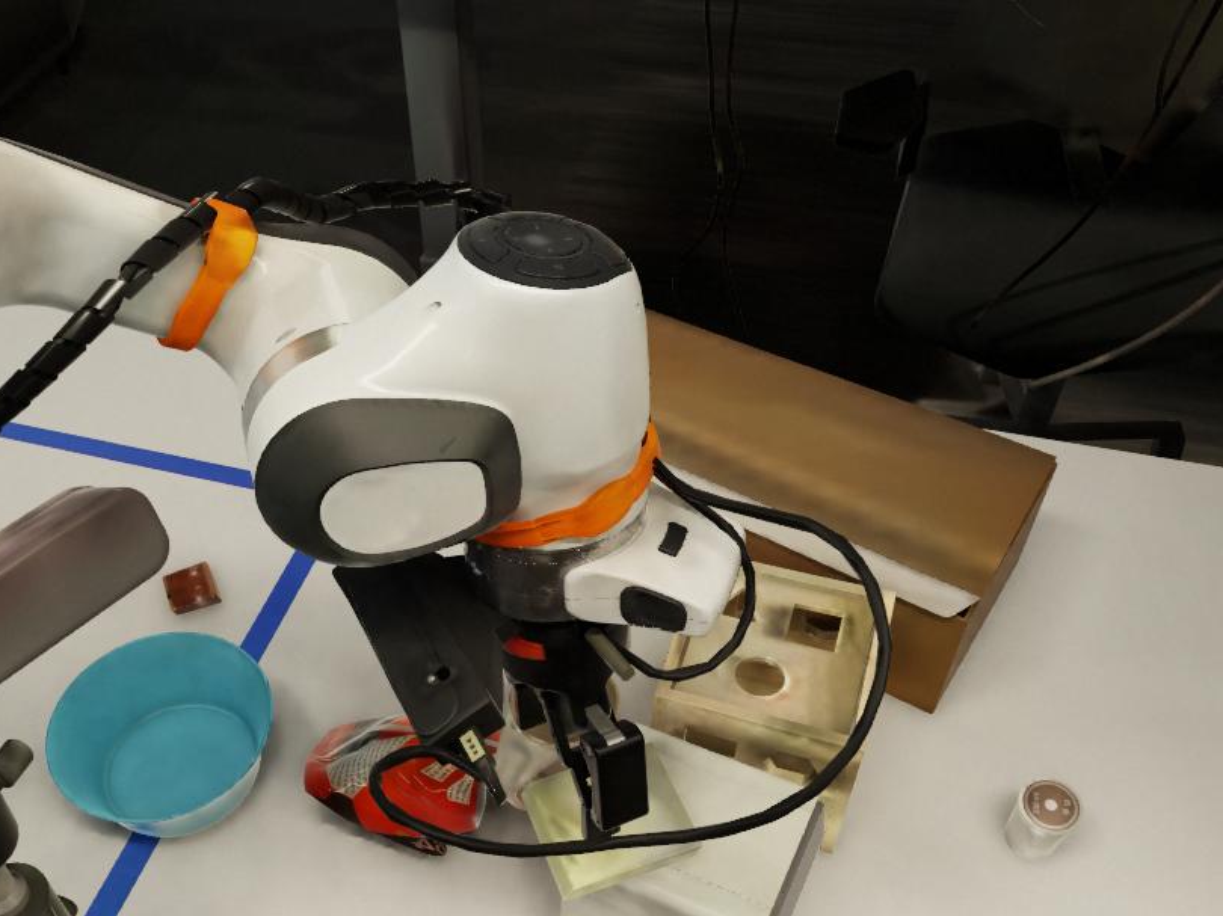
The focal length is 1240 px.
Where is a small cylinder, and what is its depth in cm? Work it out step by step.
Location: (1053, 811)
Endpoints: (1010, 846), (1070, 786)
Span in the image = √((1070 - 1010)² + (846 - 786)²) = 85 px
True span ≈ 6.1 cm
Distance from the camera = focal length × true span / span in the image = 1240 × 6.1 / 85 = 89.0 cm
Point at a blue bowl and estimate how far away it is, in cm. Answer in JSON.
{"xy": [136, 732], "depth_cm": 101.9}
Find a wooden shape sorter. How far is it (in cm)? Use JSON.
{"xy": [831, 676], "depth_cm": 84.8}
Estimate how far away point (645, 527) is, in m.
0.579
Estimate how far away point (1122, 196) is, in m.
1.811
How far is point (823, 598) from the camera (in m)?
0.893
